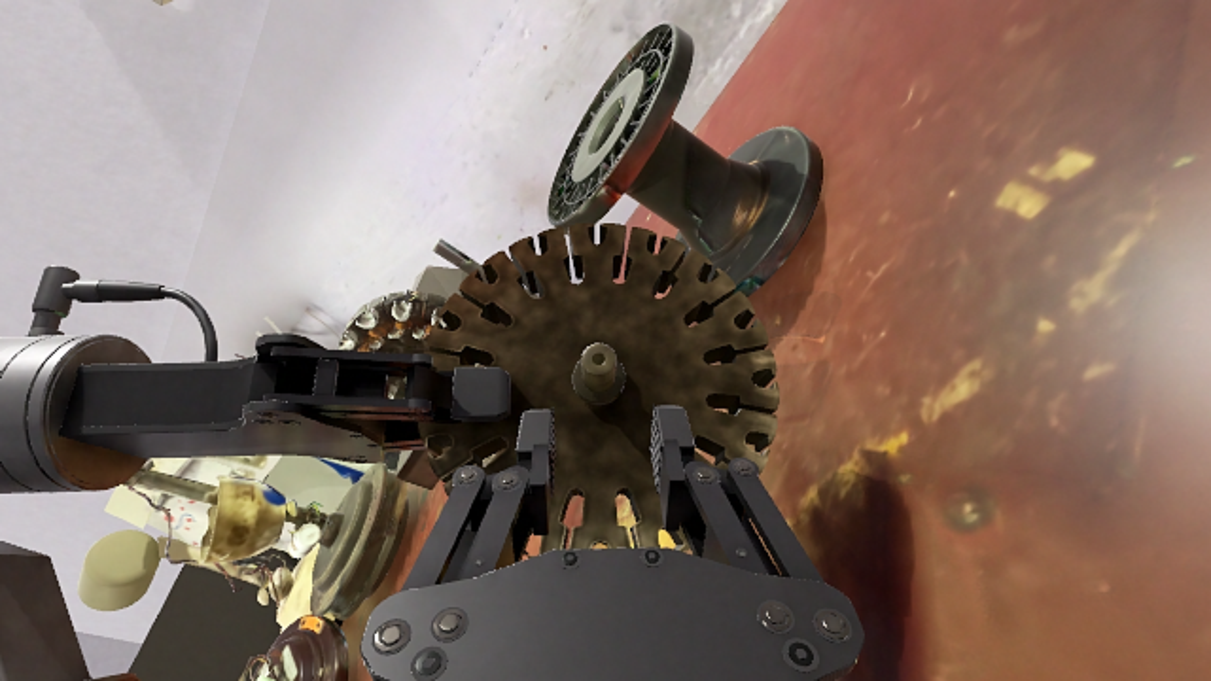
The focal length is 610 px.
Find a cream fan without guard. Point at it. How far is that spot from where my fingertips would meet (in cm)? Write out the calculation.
Where the fingertips would meet: pixel (603, 424), depth ≈ 17.6 cm
Cream fan without guard: pixel (129, 555), depth ≈ 92.0 cm
Forward = object depth - fingertip depth = 92.0 - 17.6 = 74.4 cm
Right of the fingertips ≈ -71.9 cm
Down from the fingertips ≈ 30.1 cm
Total distance = √(forward² + right² + down²) = √(74.4² + (-71.9)² + 30.1²) = 107.8 cm
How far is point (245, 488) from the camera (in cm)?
75.4
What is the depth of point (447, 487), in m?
0.206
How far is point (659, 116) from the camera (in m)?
0.320
